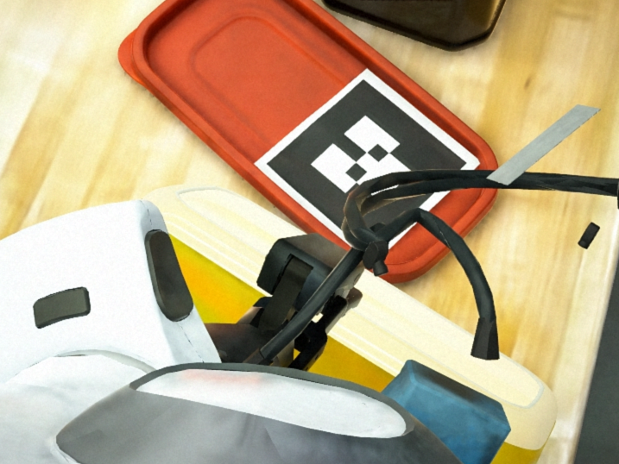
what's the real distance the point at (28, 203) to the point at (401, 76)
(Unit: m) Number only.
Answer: 0.236
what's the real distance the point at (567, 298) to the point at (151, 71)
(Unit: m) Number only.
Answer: 0.282
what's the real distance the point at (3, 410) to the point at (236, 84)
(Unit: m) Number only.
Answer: 0.473
